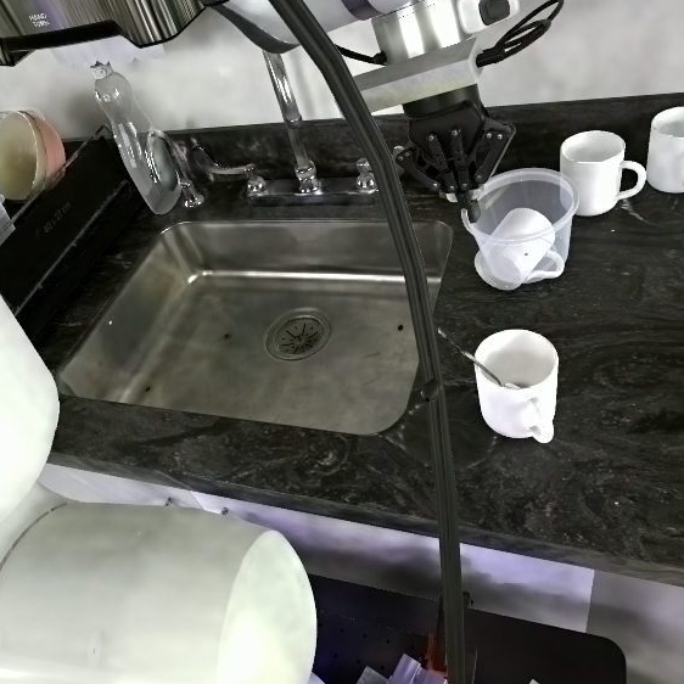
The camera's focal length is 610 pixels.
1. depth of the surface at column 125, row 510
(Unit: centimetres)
~29.6 cm
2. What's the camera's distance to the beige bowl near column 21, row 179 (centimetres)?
~102.9 cm
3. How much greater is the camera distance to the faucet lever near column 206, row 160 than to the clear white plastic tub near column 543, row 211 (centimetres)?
~35.5 cm
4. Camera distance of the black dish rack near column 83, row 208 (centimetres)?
~100.1 cm
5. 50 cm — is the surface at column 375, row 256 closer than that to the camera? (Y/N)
N
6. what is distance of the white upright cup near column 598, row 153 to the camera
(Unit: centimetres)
~84.5 cm
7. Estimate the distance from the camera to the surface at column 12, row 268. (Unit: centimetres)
~88.0 cm
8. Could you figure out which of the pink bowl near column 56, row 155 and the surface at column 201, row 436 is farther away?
the pink bowl near column 56, row 155
